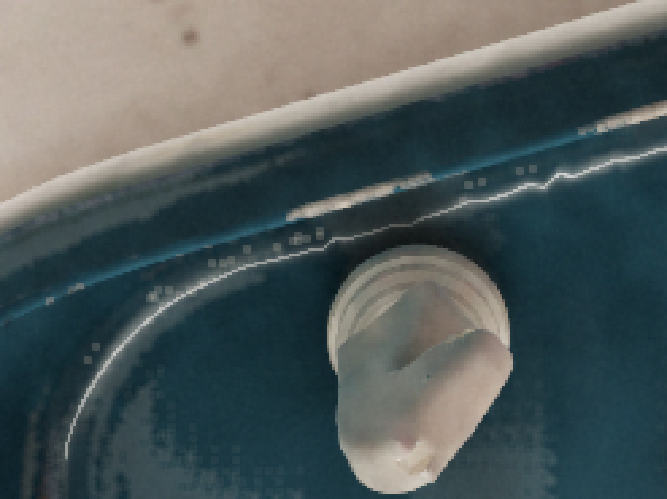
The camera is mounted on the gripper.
Input: In terms of distance to the camera, which is greater: pixel 557,66 or pixel 503,360?
Output: pixel 503,360
Input: Check whether the distance from the camera to pixel 425,49 exceeds 10 cm. Return a boolean.
Output: true
Input: Where along the depth axis is pixel 149,109, counting from the camera? A rough figure will do.
Output: 18 cm
Input: How far off is pixel 52,322 from whoever took this picture? A rough figure will do.
Output: 18 cm
Input: distance from camera to pixel 406,39? A rough figure will do.
Output: 18 cm
